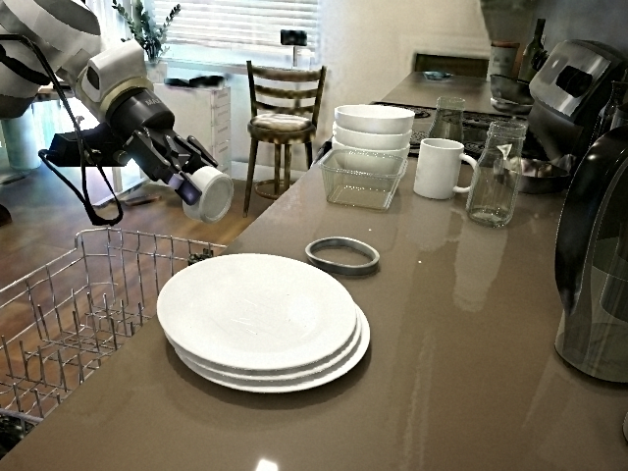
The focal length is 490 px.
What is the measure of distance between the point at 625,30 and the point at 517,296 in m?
0.903

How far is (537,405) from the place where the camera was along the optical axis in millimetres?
449

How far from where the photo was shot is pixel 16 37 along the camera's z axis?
53.0 cm

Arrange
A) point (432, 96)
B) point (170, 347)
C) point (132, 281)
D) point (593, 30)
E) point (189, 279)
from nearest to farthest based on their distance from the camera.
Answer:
point (170, 347) → point (189, 279) → point (593, 30) → point (432, 96) → point (132, 281)

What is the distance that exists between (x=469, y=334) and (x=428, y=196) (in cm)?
44.1

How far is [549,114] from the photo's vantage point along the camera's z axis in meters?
1.489

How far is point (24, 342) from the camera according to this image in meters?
1.892

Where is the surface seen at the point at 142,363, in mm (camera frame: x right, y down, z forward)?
(-162, 121, 467)

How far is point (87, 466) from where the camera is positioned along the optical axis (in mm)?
362

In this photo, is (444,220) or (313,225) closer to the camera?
(313,225)

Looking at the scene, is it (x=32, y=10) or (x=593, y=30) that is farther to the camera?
(x=593, y=30)

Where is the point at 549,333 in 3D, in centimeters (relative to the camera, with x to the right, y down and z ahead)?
(26.5, 11.0, 55.7)

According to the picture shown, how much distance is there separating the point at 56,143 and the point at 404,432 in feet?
1.711

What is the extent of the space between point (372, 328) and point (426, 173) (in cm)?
47.0

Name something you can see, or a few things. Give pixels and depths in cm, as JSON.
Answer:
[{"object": "clear glass bottle", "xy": [502, 183], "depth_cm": 78.9}, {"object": "dishwasher rack", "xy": [14, 429], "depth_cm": 58.9}, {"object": "white mug", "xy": [439, 154], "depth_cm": 90.7}, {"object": "white plate", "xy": [262, 303], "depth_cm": 52.2}, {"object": "small white ramekin", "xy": [210, 200], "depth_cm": 63.0}, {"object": "clear container", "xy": [366, 183], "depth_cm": 83.1}]

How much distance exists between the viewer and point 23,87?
0.579 meters

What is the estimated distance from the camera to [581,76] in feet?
3.597

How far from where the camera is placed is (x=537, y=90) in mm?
1403
